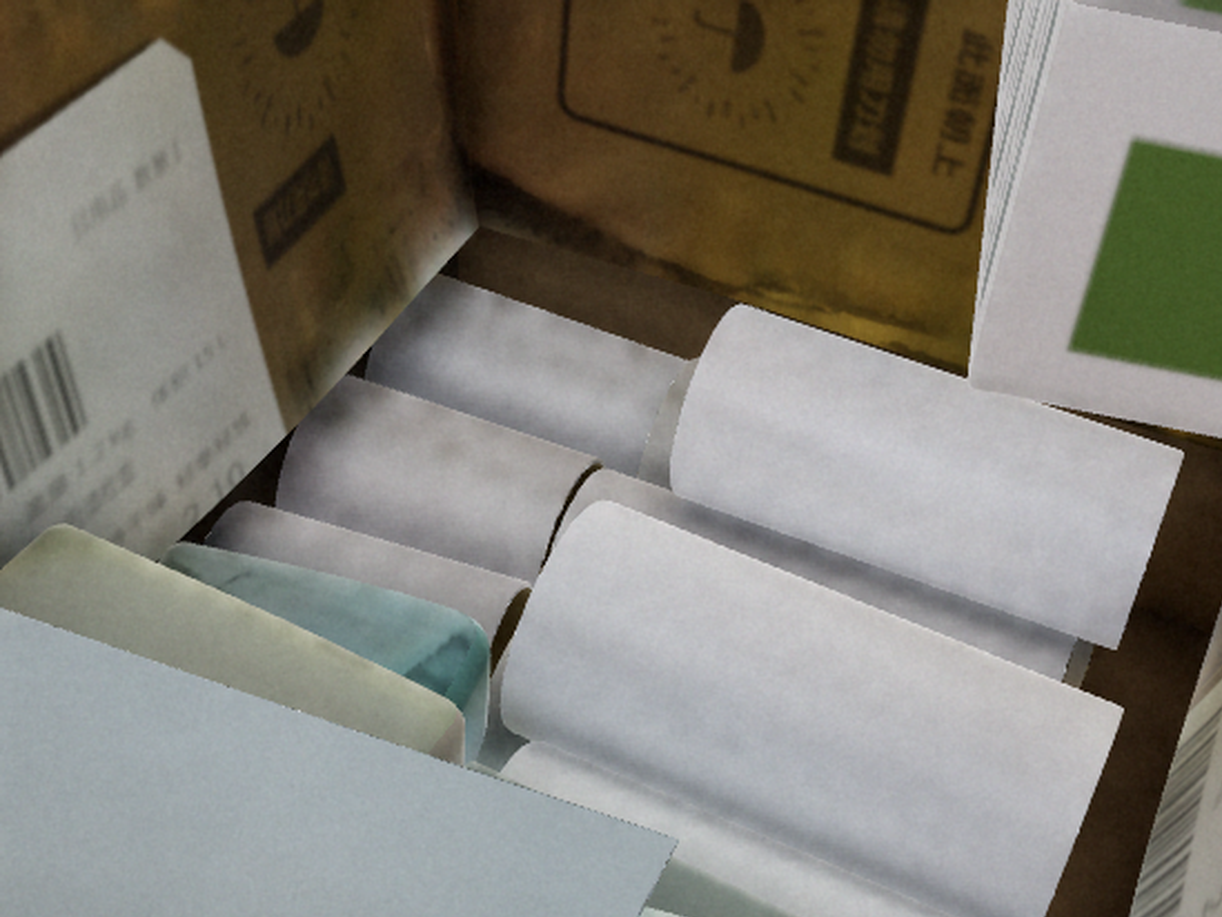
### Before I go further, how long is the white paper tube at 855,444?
3.9 inches

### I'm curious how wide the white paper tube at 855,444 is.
1.7 inches

